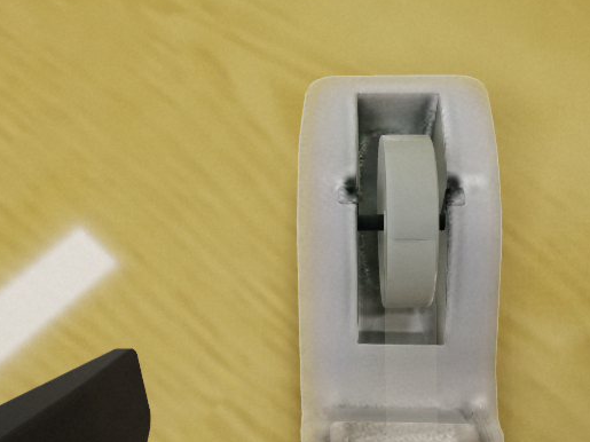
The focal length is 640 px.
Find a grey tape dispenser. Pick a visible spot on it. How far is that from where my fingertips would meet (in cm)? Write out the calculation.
Where the fingertips would meet: at (443, 374), depth: about 9.4 cm
Grey tape dispenser: at (382, 350), depth: about 16.8 cm
Ahead = object depth - fingertip depth = 16.8 - 9.4 = 7.4 cm
Right of the fingertips: about -0.6 cm
Down from the fingertips: about 0.3 cm
Straight-line distance = sqrt(ahead^2 + right^2 + down^2) = sqrt(7.4^2 + (-0.6)^2 + 0.3^2) = 7.4 cm
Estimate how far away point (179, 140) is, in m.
0.226
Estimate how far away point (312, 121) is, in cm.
16.8
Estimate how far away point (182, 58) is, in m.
0.240
